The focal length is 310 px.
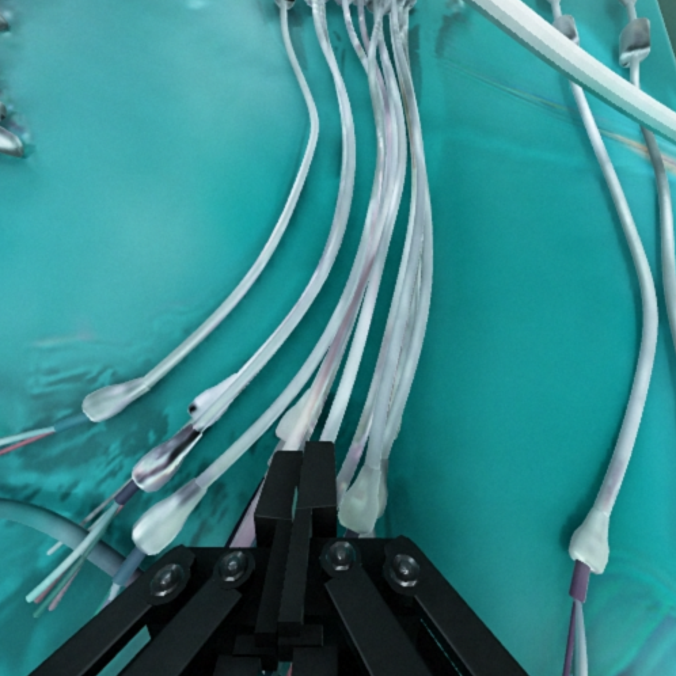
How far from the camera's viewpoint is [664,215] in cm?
17.0

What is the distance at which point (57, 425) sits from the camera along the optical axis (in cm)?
10.8

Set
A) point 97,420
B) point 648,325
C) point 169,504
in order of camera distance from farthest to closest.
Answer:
1. point 648,325
2. point 97,420
3. point 169,504

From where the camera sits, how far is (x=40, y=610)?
8.2cm

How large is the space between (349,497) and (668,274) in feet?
0.628

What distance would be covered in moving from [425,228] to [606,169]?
0.129 meters

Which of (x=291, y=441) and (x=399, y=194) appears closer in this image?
(x=291, y=441)

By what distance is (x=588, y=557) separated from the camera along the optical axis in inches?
4.00

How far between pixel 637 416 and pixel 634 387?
1.4cm

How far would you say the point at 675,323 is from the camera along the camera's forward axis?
142 millimetres

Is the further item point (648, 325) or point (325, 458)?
point (648, 325)

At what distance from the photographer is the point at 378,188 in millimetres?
146

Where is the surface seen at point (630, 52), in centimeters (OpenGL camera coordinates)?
(21.6, 21.1, -22.4)

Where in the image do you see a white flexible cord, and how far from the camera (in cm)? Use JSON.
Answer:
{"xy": [673, 129], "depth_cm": 14.3}

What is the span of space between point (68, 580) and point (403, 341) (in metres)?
0.131

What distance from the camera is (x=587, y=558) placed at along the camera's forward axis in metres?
0.102

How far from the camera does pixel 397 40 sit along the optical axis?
19.8 cm

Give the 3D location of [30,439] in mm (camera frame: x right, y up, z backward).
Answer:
(-107, -35, -106)
